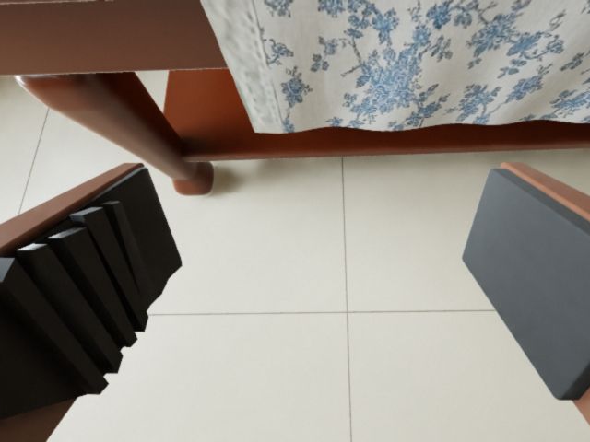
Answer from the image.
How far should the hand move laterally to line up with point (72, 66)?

Left: 10.6 inches.

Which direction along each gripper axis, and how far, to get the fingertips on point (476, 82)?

Right: 6.2 inches; up: 0.3 inches; forward: 10.4 inches.

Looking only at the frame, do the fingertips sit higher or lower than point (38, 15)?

Lower.

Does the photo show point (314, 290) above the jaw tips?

No.

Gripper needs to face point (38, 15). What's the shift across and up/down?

Left: 9.8 inches; up: 2.4 inches.

